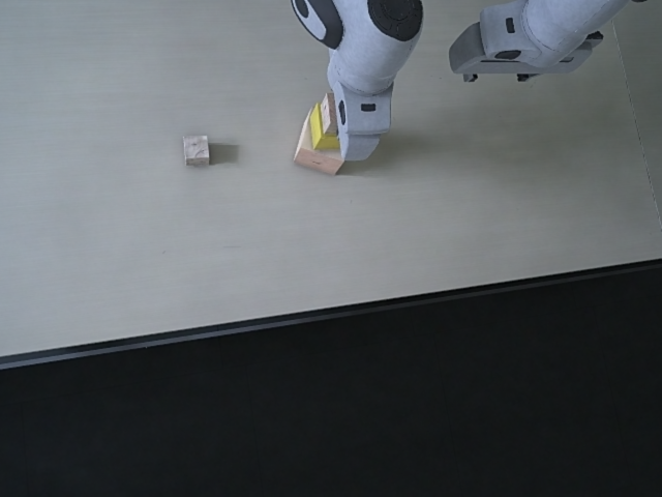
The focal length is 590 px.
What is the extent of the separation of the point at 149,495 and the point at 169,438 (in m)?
0.155

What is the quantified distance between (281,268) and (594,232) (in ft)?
2.142

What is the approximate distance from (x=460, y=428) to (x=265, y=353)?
66.0 centimetres

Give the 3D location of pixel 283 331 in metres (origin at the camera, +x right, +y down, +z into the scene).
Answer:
(-0.141, 0.251, 1.786)

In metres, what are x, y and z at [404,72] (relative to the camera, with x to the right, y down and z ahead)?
(0.148, -0.350, 1.179)

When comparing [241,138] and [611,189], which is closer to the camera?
[241,138]

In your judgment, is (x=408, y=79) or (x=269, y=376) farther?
(x=269, y=376)

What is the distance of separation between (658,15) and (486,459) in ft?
4.360

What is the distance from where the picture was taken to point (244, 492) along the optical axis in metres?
1.683

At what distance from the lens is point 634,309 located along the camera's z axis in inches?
81.21

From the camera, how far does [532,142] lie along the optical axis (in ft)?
3.986

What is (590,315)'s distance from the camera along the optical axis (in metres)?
2.020

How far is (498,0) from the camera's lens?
1.258 meters

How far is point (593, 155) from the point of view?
48.89 inches

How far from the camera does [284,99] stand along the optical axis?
1114 mm

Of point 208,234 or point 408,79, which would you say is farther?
point 408,79

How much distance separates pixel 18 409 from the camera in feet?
5.246
